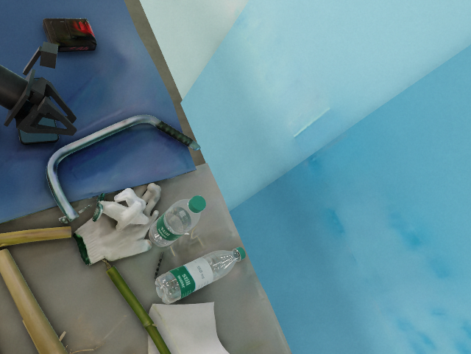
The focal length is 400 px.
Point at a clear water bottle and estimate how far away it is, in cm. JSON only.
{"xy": [204, 267], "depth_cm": 87.2}
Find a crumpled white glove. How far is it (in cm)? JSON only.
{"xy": [113, 211], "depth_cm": 84.5}
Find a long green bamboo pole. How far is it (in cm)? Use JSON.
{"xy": [157, 339], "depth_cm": 80.6}
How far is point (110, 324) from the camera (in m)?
0.80
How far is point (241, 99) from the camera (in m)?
1.70
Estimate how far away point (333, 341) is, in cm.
155.6
